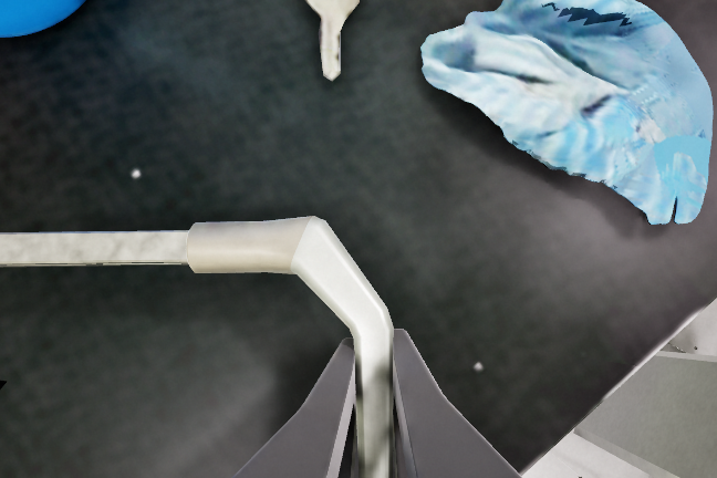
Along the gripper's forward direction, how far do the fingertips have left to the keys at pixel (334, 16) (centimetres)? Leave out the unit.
8.8
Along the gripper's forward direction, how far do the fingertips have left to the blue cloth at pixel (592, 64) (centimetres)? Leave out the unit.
7.9
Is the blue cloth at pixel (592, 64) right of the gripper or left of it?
right
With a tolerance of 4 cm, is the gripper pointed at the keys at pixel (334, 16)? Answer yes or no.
No.
